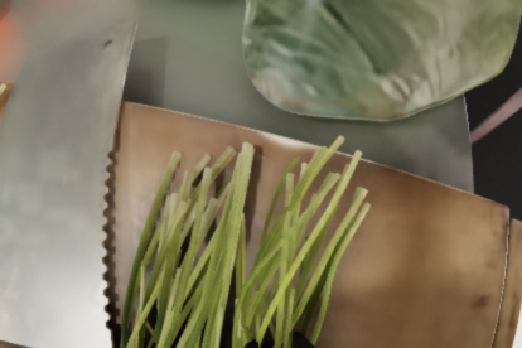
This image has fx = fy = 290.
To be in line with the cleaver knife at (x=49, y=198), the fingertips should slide 11.0 cm left.
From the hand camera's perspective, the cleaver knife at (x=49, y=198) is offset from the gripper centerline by 5.1 cm up.
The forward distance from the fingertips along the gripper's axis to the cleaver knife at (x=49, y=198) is 2.8 cm.
